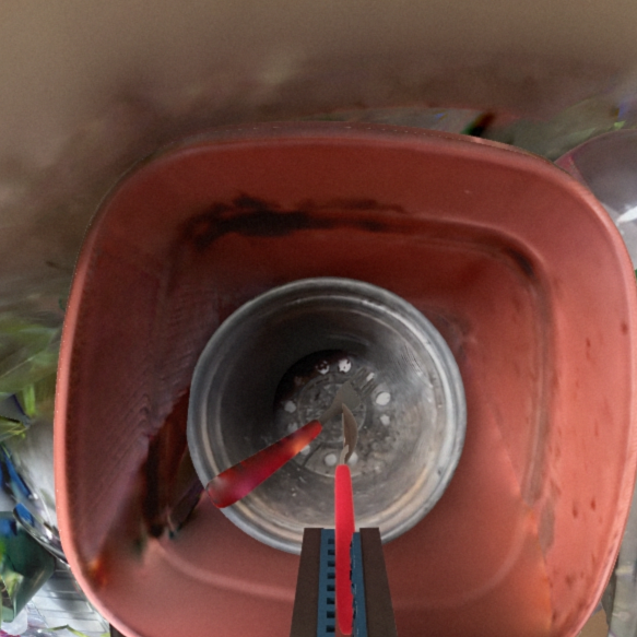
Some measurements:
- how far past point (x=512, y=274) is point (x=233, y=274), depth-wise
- 47 mm.
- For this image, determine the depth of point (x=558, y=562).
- 85 mm.
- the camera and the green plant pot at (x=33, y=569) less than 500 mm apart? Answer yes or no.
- Yes.
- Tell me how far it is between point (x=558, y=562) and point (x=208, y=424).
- 192 mm.
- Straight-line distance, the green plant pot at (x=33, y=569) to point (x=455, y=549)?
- 448 mm.
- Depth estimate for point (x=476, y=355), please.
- 190 mm.
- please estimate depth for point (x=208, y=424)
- 182 mm.
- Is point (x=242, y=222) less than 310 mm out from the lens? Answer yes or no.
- Yes.
